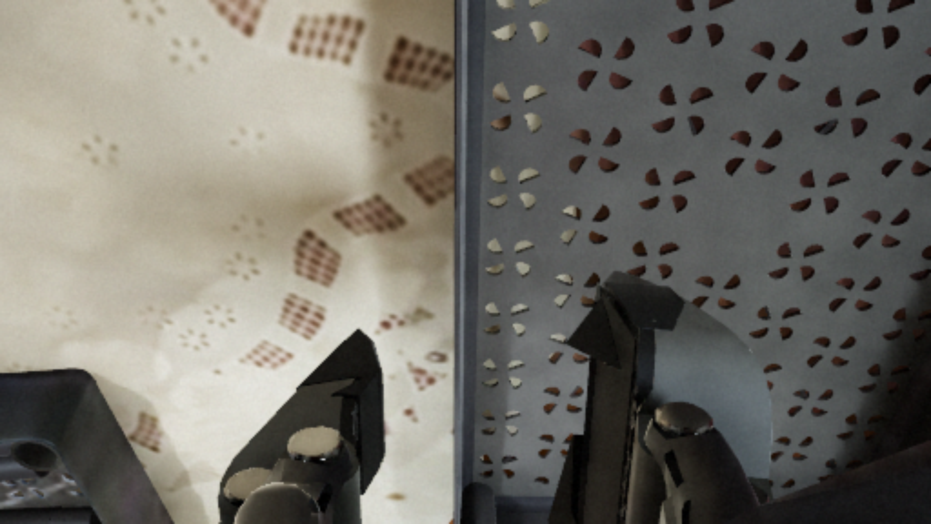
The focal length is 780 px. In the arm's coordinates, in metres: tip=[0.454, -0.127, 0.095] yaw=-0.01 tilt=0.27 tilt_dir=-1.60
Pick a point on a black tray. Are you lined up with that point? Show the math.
Black tray: pixel (755, 201)
Going straight down, the gripper lands at: (472, 186)
Error right in the image ≈ 0.083 m
Error up in the image ≈ -0.005 m
Image right, in the arm's axes = (cos(yaw), sin(yaw)) = (cos(-0.01), sin(-0.01)) = (1.000, -0.010)
Image up, in the arm's axes = (-sin(yaw), cos(yaw)) = (0.010, 1.000)
Move = error right · image right + error up · image up = 0.083 · (1.000, -0.010) + (-0.005) · (0.010, 1.000) = (0.083, -0.006) m
New position = tip + move = (0.454, -0.127) + (0.083, -0.006) = (0.537, -0.133) m
Distance to move = √(0.083² + (-0.006)²) = 0.083 m
Lined up (within 0.02 m)? 0.083 ≥ 0.02, so no
